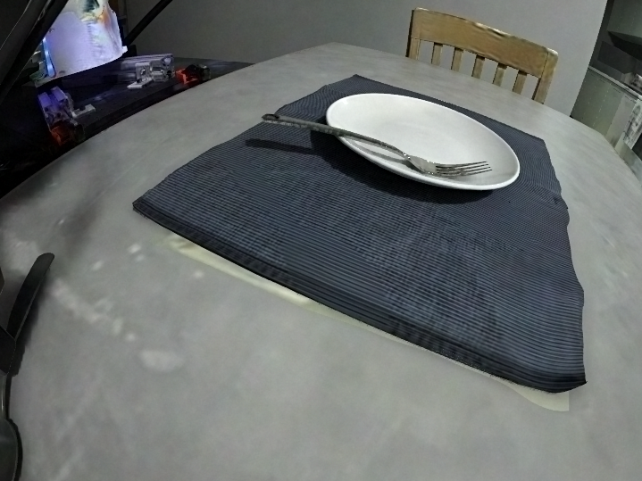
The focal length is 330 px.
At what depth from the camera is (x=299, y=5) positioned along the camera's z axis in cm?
144.5

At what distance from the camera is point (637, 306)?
0.185m

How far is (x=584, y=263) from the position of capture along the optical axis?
21.7 centimetres

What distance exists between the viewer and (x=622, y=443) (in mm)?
107

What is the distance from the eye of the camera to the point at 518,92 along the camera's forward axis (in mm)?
717

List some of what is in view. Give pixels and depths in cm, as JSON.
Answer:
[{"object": "fork", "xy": [428, 166], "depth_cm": 26.4}, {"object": "chair", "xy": [420, 28], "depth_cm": 73.8}]

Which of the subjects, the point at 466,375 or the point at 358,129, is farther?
the point at 358,129

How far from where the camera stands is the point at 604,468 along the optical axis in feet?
0.325

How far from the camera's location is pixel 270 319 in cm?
16.4

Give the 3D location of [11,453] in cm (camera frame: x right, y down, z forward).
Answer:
(-14.8, 10.2, 8.0)

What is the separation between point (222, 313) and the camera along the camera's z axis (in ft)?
0.535

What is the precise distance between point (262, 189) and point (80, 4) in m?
0.457

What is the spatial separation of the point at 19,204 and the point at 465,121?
0.481 m

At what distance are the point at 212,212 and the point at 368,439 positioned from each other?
0.170 m

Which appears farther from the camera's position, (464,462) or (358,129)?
(358,129)

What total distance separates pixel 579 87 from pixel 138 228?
1.770m

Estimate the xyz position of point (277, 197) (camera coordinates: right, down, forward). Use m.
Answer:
(-0.032, -0.031, 0.234)

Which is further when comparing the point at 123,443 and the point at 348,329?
the point at 348,329
